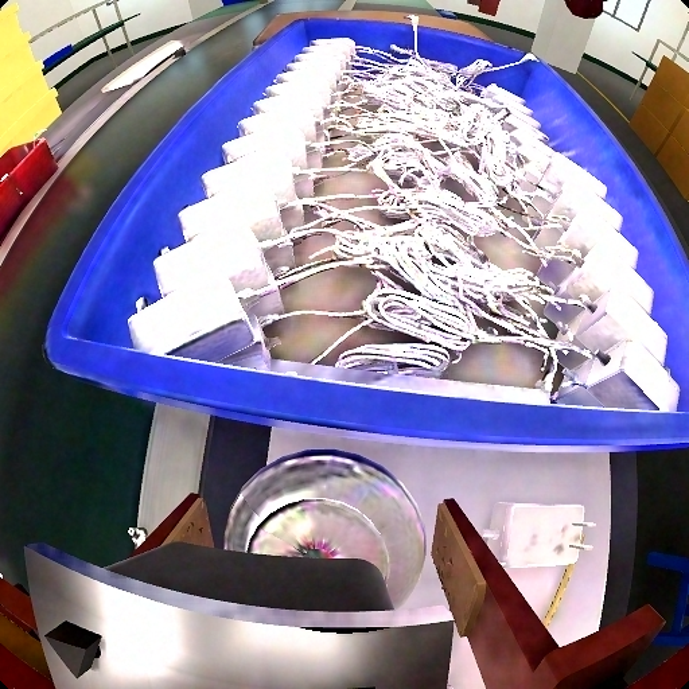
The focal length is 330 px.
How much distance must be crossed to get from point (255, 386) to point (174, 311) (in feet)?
0.21

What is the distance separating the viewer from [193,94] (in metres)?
0.38

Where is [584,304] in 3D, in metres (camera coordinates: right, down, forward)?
(0.141, -0.023, 0.158)

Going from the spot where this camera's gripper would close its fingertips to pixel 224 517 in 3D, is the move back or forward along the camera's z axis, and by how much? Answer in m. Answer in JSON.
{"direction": "forward", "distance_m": 0.075}

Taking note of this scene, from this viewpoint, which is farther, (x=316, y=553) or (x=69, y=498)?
(x=69, y=498)

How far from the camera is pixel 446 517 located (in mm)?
86

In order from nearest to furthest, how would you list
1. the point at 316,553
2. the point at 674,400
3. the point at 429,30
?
1. the point at 316,553
2. the point at 674,400
3. the point at 429,30

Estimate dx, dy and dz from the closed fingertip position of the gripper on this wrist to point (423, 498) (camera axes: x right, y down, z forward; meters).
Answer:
(0.053, 0.026, 0.074)

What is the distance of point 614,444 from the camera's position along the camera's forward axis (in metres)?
0.09

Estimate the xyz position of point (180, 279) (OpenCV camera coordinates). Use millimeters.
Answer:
(-74, -30, 137)

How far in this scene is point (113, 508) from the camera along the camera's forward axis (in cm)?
16.1

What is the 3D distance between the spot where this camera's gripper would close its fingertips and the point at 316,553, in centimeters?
2.5

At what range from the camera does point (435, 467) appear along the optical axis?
0.18 meters

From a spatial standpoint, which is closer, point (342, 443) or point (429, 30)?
point (342, 443)

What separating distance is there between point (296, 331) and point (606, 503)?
0.24m

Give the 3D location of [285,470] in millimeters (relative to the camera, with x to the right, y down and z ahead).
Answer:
(-17, 36, 89)

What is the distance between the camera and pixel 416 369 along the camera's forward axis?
0.610ft

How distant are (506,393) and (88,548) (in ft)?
0.96

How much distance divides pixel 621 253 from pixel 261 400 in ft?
0.72

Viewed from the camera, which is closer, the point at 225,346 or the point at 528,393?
the point at 225,346

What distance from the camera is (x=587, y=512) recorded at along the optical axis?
6.24 inches

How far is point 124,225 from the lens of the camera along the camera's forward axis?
13.3 cm

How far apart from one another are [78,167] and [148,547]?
20.58 inches

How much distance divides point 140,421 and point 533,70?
599 mm

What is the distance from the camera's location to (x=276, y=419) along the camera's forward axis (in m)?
0.10

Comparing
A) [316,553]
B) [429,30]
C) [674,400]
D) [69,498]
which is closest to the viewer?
[316,553]

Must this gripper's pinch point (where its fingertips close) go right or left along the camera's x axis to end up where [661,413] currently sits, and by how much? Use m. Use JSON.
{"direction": "right", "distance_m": 0.141}
